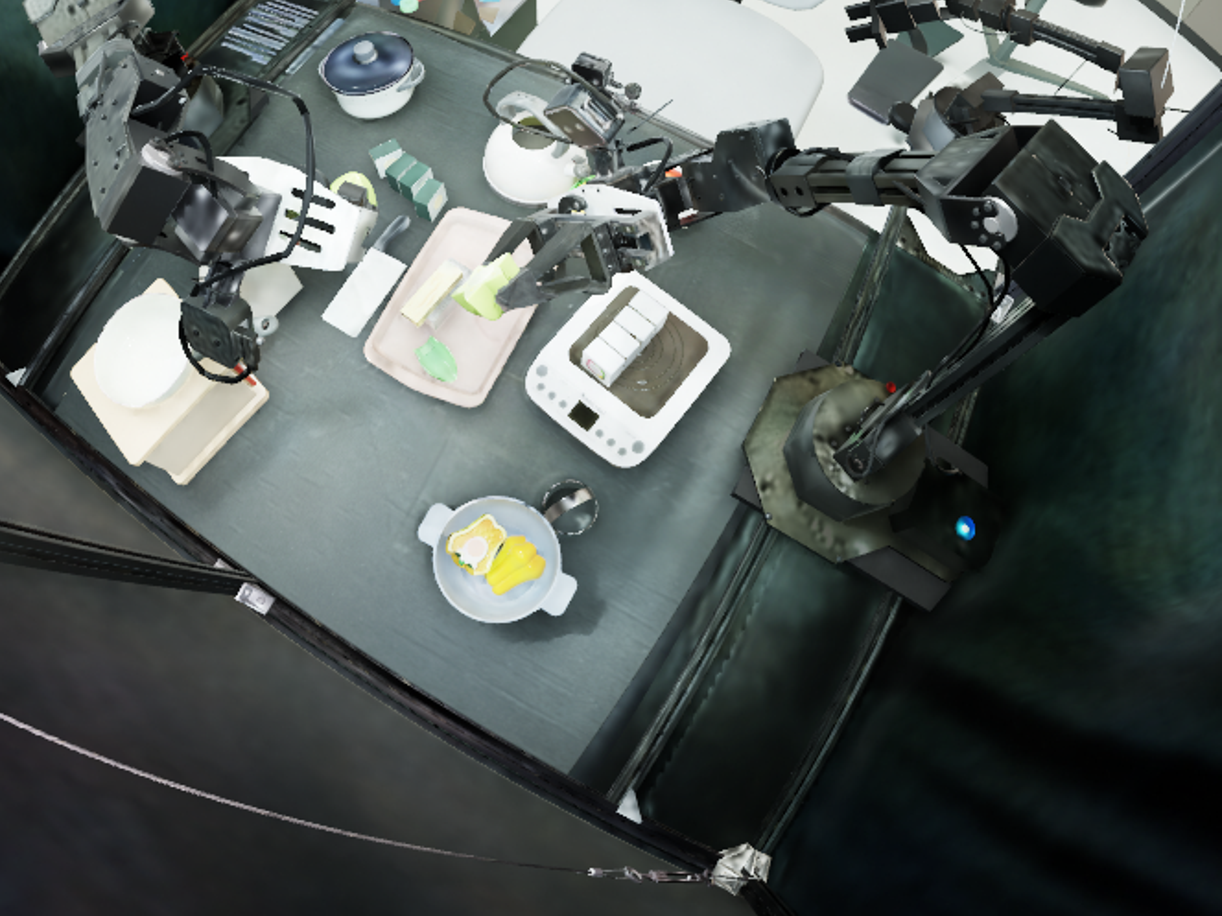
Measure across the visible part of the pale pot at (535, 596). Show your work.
Real size ~ 12.1 cm
Opposite edges: (433, 568), (559, 550)
Size in the image = sqrt((559 - 433)**2 + (568 - 550)**2) = 127 px
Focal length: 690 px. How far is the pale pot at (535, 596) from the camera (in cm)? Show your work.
Depth = focal length * real size / size in the image = 690 * 12.1 / 127 = 65.7 cm
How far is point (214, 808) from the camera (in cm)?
25.3
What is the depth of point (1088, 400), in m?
0.485
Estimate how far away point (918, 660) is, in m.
0.559
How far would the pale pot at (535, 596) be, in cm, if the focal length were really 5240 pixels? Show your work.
Depth = focal length * real size / size in the image = 5240 * 12.1 / 127 = 499.2 cm
